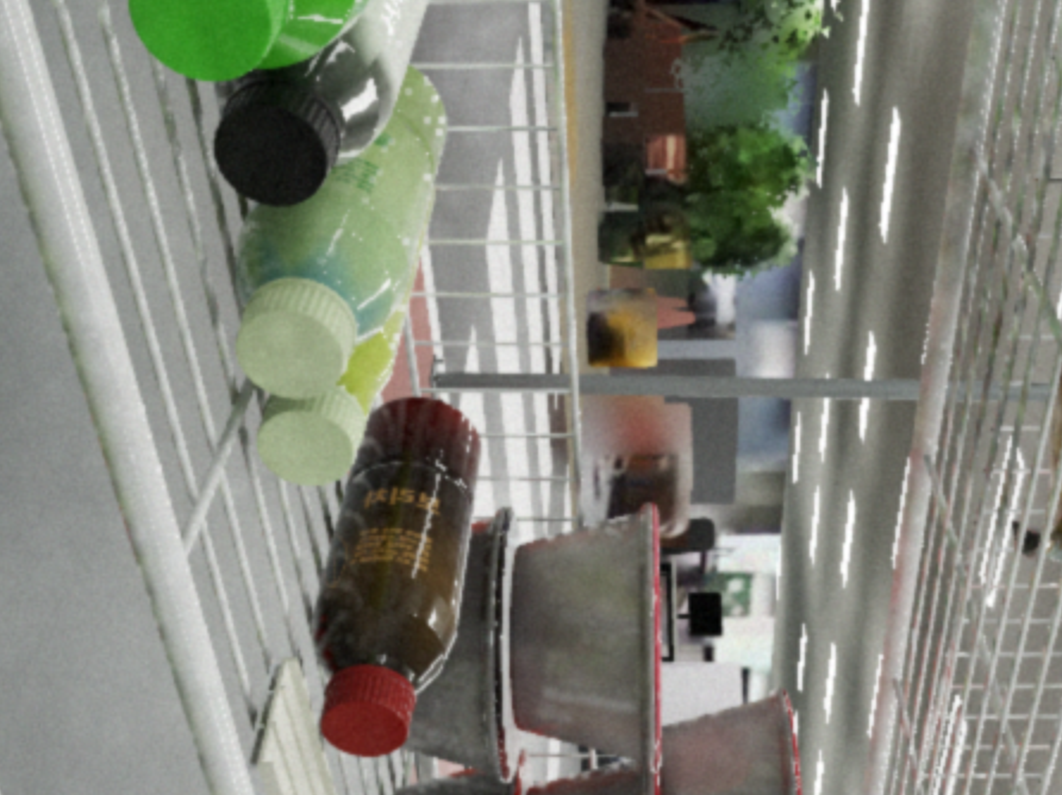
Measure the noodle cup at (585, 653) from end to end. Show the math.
Physical size ≈ 9.8 cm
Opposite edges: (585, 526), (585, 747)
Size in pixels = 747 - 526 = 221 px
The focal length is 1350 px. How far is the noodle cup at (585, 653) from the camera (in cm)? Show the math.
Depth = focal length × physical size / size in pixels = 1350 × 9.8 / 221 = 59.9 cm
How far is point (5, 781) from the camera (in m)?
1.04
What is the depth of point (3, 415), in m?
1.04
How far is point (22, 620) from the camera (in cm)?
106.9
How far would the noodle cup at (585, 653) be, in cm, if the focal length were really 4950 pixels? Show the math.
Depth = focal length × physical size / size in pixels = 4950 × 9.8 / 221 = 219.5 cm
